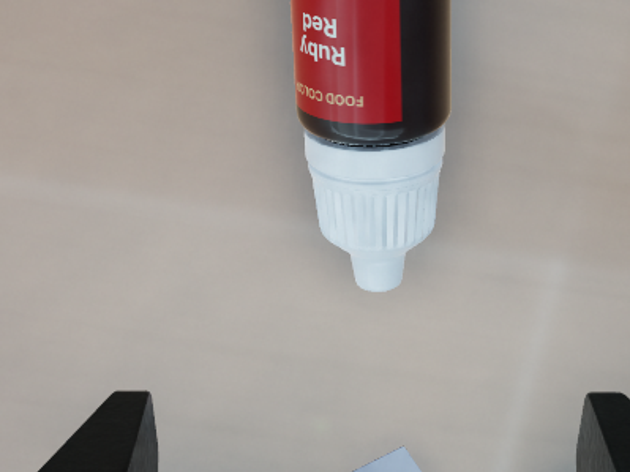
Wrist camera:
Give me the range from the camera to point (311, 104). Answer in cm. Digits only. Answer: 16.7
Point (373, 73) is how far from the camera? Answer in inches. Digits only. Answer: 6.4
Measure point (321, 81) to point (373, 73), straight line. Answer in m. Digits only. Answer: 0.007
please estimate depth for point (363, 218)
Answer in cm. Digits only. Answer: 17.2
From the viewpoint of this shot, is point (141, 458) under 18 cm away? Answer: yes
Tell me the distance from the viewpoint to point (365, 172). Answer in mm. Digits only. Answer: 168
